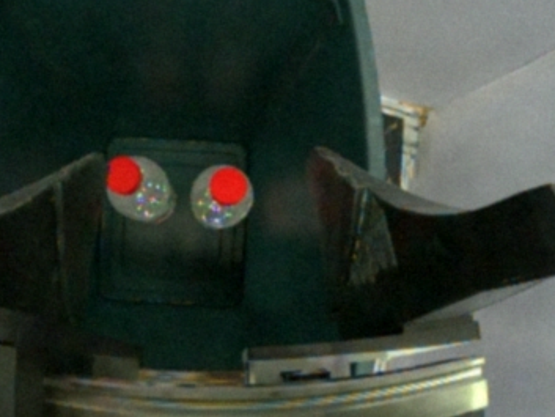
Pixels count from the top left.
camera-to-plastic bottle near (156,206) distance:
13.3 in
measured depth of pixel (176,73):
12.2 in
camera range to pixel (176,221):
19.7 in
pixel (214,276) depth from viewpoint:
19.9 in
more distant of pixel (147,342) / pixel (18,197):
pixel (147,342)
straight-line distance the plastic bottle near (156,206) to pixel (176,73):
5.2 in
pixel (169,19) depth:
9.1 in
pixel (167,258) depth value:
19.4 in
